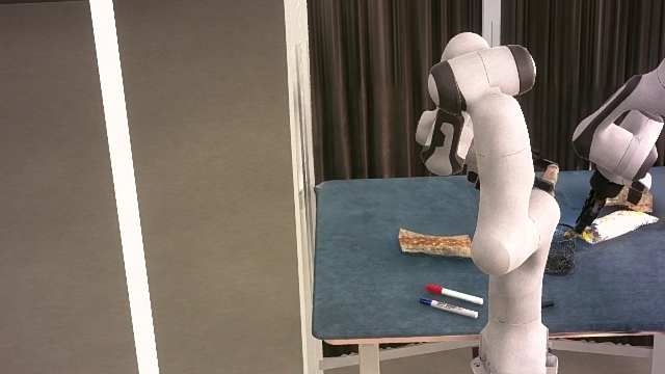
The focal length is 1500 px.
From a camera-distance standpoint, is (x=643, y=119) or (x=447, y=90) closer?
(x=447, y=90)

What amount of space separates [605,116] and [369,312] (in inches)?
28.01

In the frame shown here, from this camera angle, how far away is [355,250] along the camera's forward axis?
3702 millimetres

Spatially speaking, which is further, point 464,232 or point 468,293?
point 464,232

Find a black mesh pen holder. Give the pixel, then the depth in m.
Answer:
(553, 269), 3.552 m

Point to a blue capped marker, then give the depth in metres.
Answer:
(464,313), 3.423 metres

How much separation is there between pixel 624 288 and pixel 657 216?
350mm

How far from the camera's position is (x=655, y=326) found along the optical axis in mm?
3369

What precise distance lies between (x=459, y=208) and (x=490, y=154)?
2.982 ft

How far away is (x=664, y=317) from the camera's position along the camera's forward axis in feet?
11.122

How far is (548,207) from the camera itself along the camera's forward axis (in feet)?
10.129

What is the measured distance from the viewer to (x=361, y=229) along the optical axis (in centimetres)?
379.3

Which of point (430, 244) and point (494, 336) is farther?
point (430, 244)

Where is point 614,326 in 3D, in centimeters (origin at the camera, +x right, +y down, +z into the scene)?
(63.6, 31.5, 337.2)

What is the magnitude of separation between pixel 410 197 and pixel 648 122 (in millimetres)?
809

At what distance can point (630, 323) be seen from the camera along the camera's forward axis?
337.5 centimetres

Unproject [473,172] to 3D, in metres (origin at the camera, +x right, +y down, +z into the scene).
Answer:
(0.329, -0.033, 3.496)

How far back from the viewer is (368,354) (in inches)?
145.55

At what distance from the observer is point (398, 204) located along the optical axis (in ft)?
12.781
